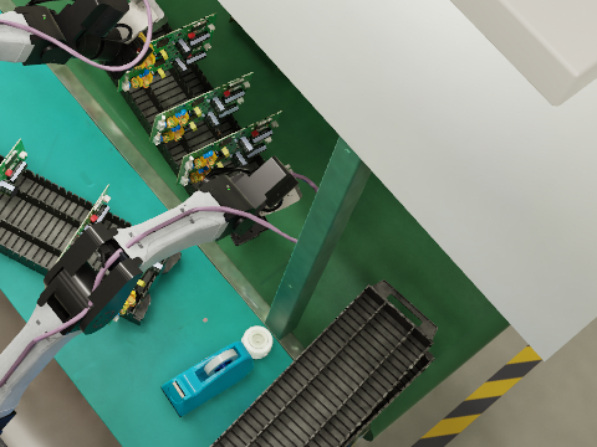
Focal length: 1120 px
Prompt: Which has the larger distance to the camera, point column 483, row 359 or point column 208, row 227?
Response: Point column 483, row 359

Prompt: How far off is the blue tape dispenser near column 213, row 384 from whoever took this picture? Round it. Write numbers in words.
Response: Six feet

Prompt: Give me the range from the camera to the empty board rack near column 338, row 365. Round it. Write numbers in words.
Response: Six feet

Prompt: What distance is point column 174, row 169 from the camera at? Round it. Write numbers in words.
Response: Six feet

